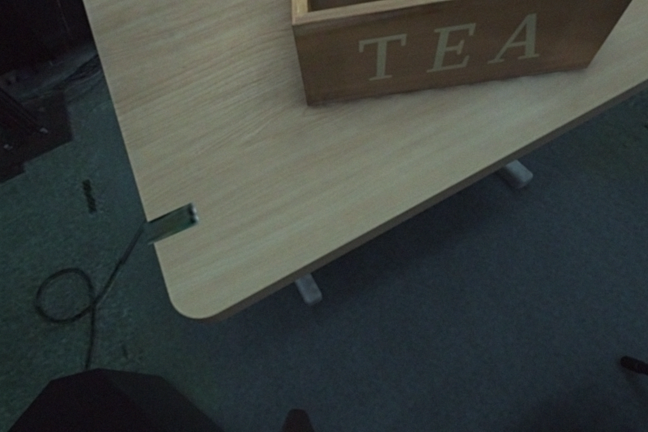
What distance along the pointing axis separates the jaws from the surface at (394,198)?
Something like 15.4 cm.

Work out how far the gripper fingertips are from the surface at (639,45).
Around 38.2 cm to the surface at (639,45).

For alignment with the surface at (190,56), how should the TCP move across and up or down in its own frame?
It's 11.4 cm to the left and 16.0 cm up.

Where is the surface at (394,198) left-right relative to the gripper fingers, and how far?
About 6.8 cm to the right.

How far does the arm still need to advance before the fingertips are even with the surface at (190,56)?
Approx. 31.2 cm.

